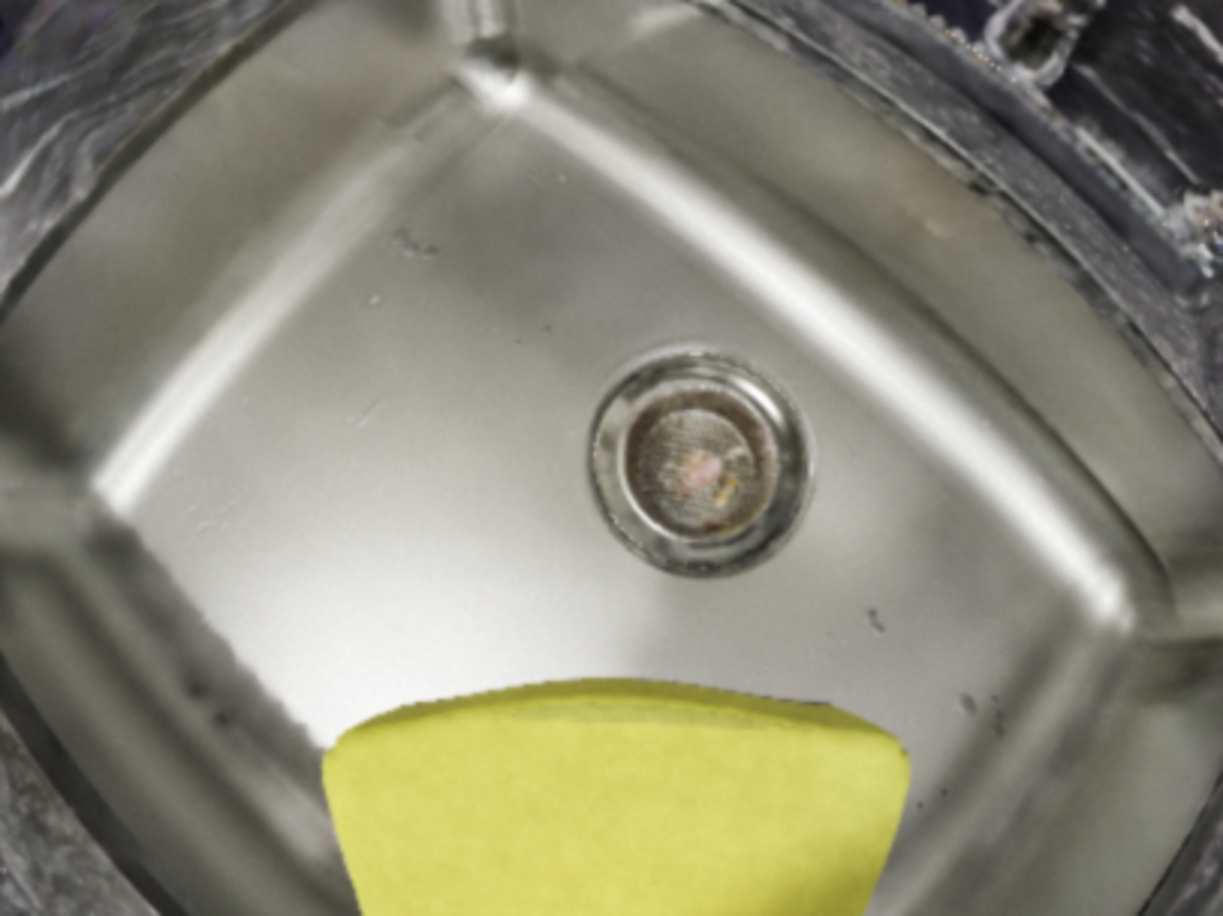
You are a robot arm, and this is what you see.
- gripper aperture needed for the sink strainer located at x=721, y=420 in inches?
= 4
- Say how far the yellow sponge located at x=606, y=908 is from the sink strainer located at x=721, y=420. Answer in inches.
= 12
